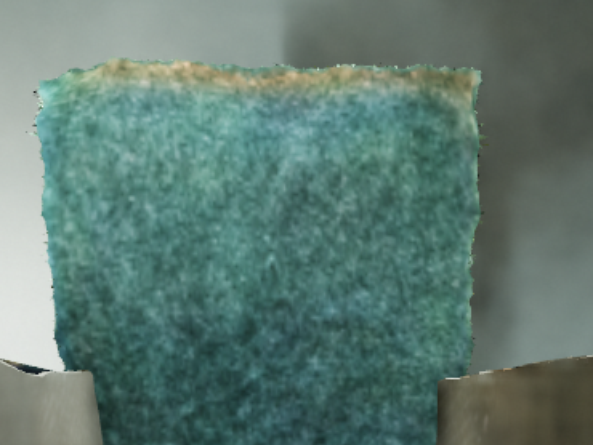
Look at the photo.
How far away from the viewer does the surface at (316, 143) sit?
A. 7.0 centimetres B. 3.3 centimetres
A
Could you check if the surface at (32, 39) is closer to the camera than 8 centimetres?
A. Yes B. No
B
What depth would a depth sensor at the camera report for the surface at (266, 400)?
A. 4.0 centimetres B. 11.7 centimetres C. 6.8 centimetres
C
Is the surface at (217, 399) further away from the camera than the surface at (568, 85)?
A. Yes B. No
B
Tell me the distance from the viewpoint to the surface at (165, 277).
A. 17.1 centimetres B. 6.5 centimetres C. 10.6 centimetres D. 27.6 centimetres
B
